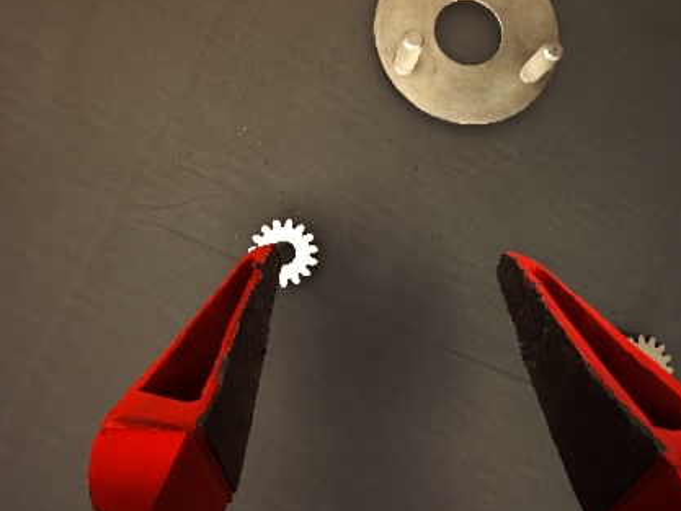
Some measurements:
Question: Which one's further back, the silver gear at pixel (286, 278) or the surface at (675, 38)? Reply in plain English.
Answer: Ranking the silver gear at pixel (286, 278) and the surface at (675, 38) by depth, the farther comes out as the surface at (675, 38).

Question: how far apart the surface at (2, 506) and the silver gear at pixel (286, 278)
Reply in plain English.
Answer: The distance from the surface at (2, 506) to the silver gear at pixel (286, 278) is 22.7 cm.

Question: How much depth separates the surface at (304, 270) from the surface at (583, 141)? Reply in plain English.
Answer: From the viewpoint, the surface at (583, 141) is farther than the surface at (304, 270) by approximately 3.4 cm.

Question: Does the surface at (680, 198) fall at a range of less than 50 cm from the camera? Reply YES or NO.
Answer: YES

Question: How far off is the surface at (489, 149) from whoever took this picture? Reply in plain English.
Answer: Relative to the camera, the surface at (489, 149) sits at a depth of 23.2 cm.

